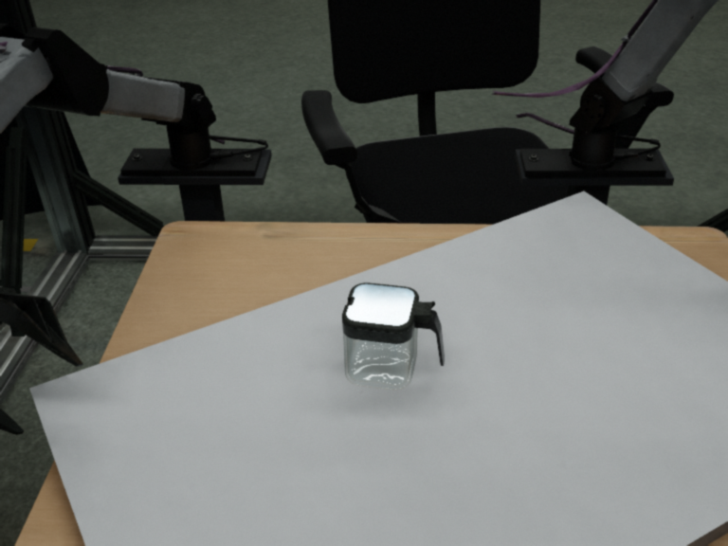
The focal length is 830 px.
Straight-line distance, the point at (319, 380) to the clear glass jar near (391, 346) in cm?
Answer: About 10.3 centimetres
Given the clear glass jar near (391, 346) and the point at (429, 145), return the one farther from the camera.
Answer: The point at (429, 145)
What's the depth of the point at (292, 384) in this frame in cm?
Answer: About 90.4 centimetres
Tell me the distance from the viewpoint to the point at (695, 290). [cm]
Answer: About 102.5 centimetres
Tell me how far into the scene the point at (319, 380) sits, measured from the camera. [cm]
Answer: About 90.8 centimetres
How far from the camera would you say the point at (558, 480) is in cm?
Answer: About 78.7 centimetres
